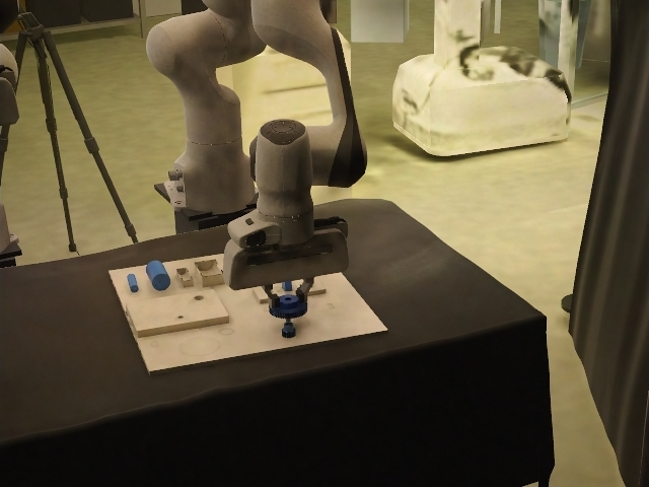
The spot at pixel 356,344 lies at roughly 1.94 m from the camera.
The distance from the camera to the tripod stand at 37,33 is 3.51 m.
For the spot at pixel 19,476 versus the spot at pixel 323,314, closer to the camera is the spot at pixel 19,476.
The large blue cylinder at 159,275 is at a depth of 2.11 m.
